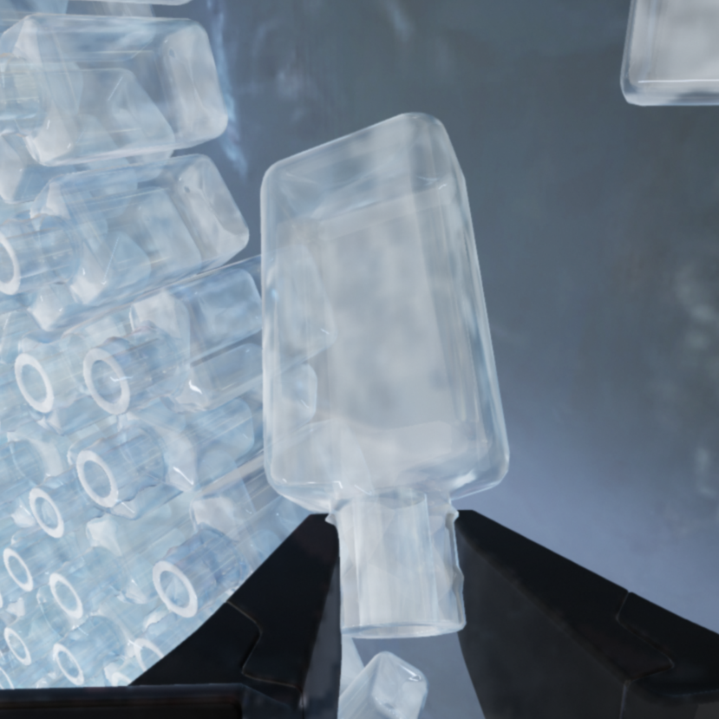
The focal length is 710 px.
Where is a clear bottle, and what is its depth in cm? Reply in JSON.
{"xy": [338, 258], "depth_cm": 11.1}
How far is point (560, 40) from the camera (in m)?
0.16
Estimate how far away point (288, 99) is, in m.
0.21
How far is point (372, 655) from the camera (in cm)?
27.6
